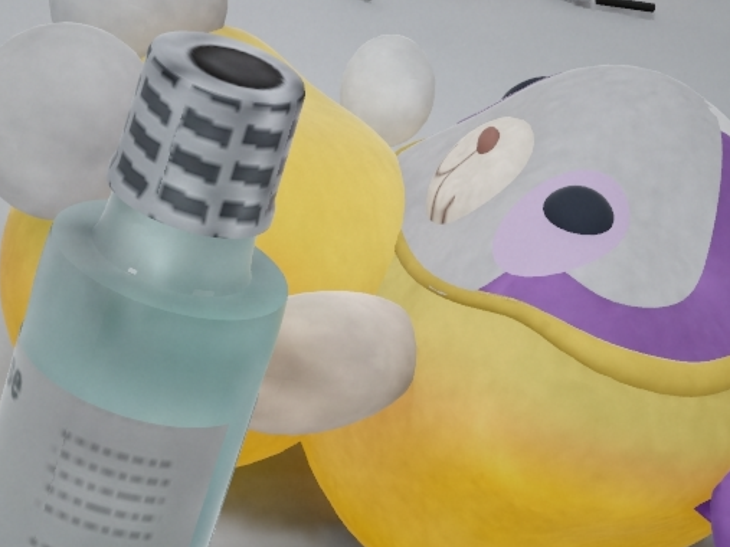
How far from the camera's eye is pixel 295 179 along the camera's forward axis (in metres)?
0.61

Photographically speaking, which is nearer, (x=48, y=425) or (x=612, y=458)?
(x=48, y=425)

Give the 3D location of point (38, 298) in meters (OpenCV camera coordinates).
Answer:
(-0.053, 0.004, 0.515)

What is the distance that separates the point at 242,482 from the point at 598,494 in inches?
3.79

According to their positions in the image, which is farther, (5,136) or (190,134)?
(5,136)

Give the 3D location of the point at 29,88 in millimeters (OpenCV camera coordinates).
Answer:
(-62, -34, 588)

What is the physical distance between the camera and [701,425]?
0.58 metres

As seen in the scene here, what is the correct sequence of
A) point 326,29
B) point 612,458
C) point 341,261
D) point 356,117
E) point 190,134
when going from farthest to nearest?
point 326,29 → point 356,117 → point 341,261 → point 612,458 → point 190,134

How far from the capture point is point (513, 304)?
22.98 inches

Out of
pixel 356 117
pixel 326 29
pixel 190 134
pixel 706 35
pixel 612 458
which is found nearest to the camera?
pixel 190 134

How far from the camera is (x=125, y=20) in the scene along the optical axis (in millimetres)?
656

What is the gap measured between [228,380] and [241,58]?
2.03 inches

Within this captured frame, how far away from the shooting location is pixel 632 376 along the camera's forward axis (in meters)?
0.57

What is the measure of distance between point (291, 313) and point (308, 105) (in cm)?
7.5

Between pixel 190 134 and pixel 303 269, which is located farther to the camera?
pixel 303 269

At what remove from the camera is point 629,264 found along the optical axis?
1.949ft

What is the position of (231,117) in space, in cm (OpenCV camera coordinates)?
(-2.1, -2.4, 49.6)

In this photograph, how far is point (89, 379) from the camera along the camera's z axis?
509mm

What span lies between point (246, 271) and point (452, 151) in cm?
12.9

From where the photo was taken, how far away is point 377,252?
624mm

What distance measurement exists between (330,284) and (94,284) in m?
0.11

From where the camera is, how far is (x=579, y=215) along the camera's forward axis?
1.956ft

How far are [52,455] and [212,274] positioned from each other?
0.130ft
